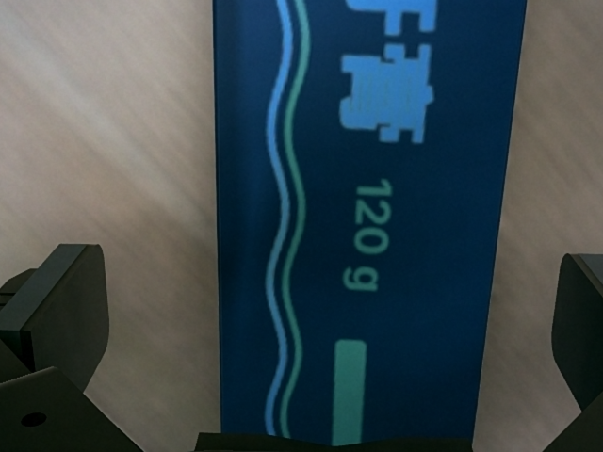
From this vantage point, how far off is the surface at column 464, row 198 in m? about 0.141 meters
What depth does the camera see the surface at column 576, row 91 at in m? about 0.172 meters
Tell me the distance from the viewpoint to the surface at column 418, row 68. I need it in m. about 0.133 meters
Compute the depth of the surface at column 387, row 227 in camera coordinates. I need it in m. about 0.144 meters
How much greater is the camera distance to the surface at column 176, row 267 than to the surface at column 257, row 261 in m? about 0.047 meters
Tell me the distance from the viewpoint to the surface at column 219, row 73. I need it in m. about 0.136 meters
